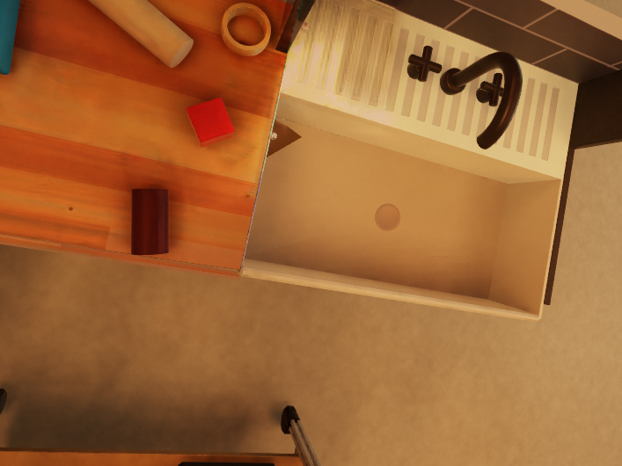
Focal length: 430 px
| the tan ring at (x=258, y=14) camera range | 36.5 cm |
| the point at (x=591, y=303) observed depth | 115.8 cm |
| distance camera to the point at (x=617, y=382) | 119.3 cm |
